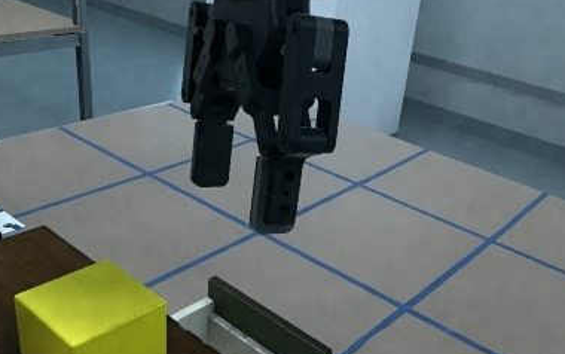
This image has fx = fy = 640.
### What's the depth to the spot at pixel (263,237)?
approx. 87.6 cm

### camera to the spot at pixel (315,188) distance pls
approx. 102.9 cm

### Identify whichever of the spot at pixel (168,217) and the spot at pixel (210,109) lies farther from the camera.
the spot at pixel (168,217)

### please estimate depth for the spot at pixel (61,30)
approx. 180.7 cm

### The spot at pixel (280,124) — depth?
approx. 28.4 cm

